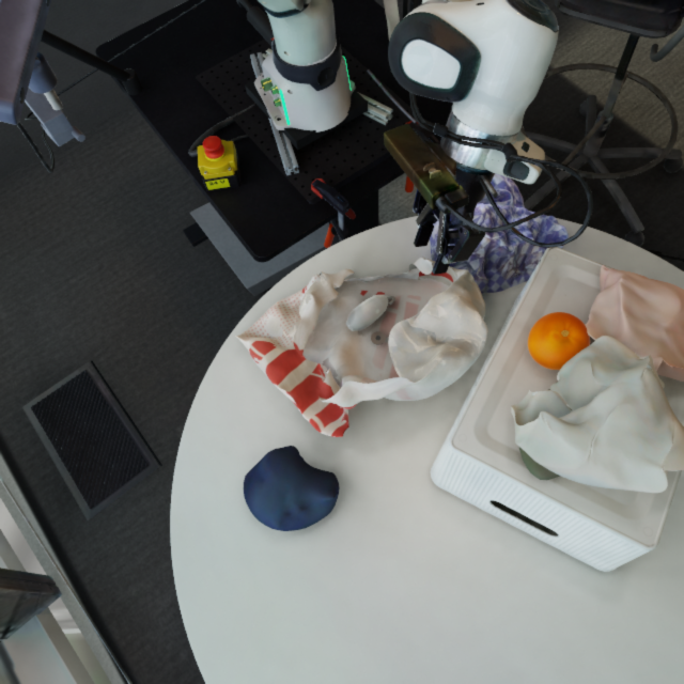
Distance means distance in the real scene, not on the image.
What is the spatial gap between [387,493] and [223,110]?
885mm

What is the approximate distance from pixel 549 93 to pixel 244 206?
63.27 inches

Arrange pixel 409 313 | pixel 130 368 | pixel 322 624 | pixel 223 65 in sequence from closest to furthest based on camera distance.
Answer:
pixel 322 624, pixel 409 313, pixel 223 65, pixel 130 368

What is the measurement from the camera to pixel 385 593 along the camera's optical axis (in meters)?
0.826

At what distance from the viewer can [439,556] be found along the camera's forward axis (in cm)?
84.2

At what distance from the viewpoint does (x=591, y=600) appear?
2.639ft

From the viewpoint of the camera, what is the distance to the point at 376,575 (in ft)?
2.746

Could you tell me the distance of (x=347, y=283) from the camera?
1.053 meters

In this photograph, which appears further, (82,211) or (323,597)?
(82,211)

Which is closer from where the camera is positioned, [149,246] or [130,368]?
[130,368]

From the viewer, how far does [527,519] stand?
0.856 m

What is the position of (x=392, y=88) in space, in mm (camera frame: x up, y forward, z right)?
(548, 1264, 110)

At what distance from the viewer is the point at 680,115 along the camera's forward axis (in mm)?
2133

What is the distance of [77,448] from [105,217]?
856mm

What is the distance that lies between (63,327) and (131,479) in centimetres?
59.0

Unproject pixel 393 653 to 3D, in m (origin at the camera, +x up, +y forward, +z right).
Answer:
(-0.422, 0.792, 0.070)

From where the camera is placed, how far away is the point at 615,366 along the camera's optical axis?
2.269 ft
